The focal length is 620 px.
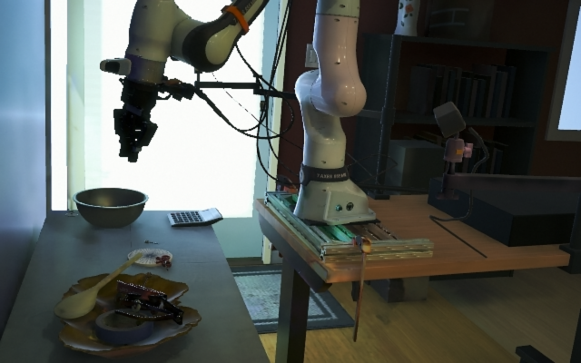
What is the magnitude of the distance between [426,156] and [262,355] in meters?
2.079

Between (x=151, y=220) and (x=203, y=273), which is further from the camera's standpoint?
(x=151, y=220)

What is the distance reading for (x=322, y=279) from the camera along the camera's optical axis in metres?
1.451

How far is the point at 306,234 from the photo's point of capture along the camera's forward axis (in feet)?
5.175

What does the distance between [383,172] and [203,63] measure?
942mm

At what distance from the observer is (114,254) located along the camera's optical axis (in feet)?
4.868

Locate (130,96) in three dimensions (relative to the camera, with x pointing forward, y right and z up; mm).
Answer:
(1308, -337, 178)

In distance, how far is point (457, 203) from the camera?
189.9 centimetres

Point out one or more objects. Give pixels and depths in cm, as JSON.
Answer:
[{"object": "wooden spoon", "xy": [73, 307], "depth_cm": 110.1}, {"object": "steel bowl", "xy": [126, 209], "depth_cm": 161.4}, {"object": "calculator", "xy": [195, 218], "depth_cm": 174.6}]

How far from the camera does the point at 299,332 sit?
68.36 inches

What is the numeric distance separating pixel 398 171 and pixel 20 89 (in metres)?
2.004

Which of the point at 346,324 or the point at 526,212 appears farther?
the point at 346,324

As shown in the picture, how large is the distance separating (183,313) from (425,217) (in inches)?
40.48

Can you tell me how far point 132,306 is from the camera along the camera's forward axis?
111.7 centimetres

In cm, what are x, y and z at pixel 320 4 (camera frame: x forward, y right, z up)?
(154.9, 7.6, 43.9)

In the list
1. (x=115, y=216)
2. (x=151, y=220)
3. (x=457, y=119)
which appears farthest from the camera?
(x=151, y=220)

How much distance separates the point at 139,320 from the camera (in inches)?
43.76

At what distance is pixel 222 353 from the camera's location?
1080mm
